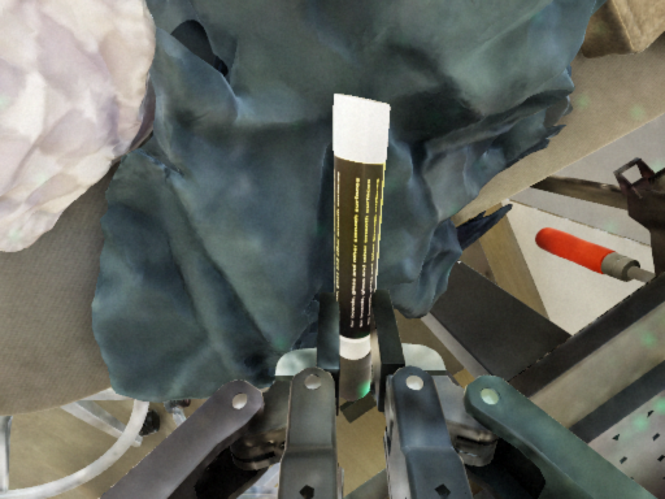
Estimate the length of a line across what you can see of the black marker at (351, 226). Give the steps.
Physical size: about 1.5 cm
Endpoints: (334, 226), (380, 226)
Size in the image = 380 - 334 = 46 px
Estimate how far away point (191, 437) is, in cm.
8.8
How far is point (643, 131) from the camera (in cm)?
57.6
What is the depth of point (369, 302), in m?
0.136
